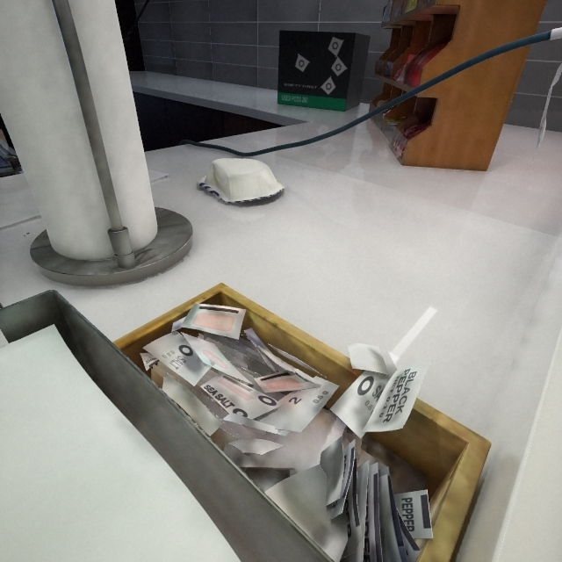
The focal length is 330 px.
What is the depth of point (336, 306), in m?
0.32
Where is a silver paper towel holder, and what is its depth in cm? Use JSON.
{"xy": [162, 255], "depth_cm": 35.0}
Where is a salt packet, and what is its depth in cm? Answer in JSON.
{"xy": [244, 397], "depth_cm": 16.9}
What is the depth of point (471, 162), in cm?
70.9
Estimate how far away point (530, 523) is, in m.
0.09
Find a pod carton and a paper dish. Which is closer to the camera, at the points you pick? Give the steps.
Pod carton: at (335, 80), depth: about 127.9 cm
Paper dish: at (255, 173), depth: about 51.8 cm
Comparison: 51.8 < 127.9
Closer: paper dish
